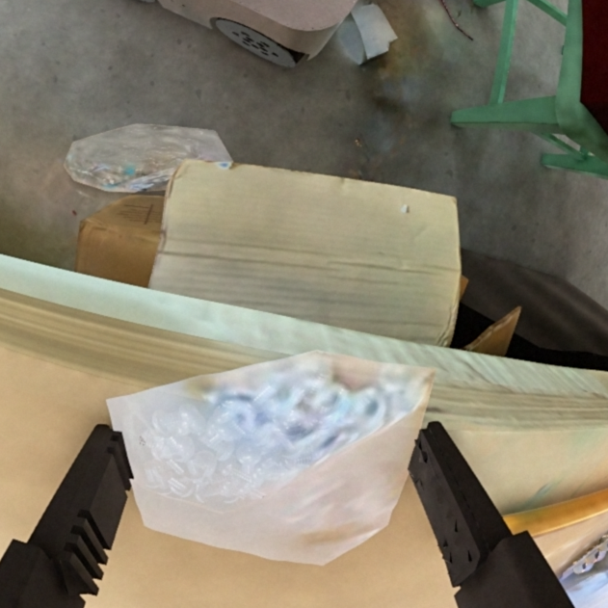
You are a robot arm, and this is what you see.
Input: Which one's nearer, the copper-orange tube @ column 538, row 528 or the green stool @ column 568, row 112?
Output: Going with the copper-orange tube.
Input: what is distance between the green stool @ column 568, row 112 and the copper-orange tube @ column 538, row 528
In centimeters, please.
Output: Roughly 55.0 centimeters.
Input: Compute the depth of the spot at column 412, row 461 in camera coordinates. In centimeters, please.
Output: I'd estimate 8.7 centimeters.
